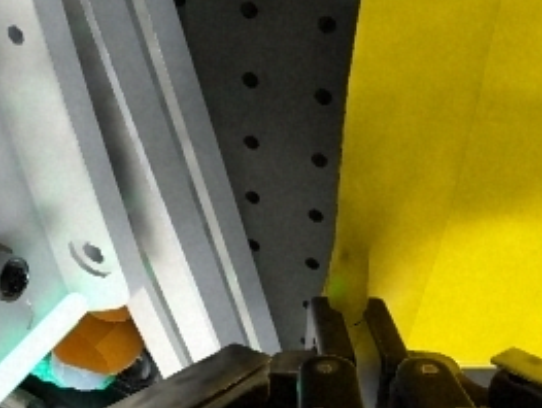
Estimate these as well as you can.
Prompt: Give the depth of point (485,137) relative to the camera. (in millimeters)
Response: 179 millimeters.

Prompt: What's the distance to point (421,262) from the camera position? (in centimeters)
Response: 20.4 centimeters.

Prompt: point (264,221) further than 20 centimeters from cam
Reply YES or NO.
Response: YES.

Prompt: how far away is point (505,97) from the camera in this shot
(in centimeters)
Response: 17.0 centimeters.

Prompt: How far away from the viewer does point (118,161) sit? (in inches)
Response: 8.0 inches.

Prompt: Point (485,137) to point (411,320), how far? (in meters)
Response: 0.080 meters.

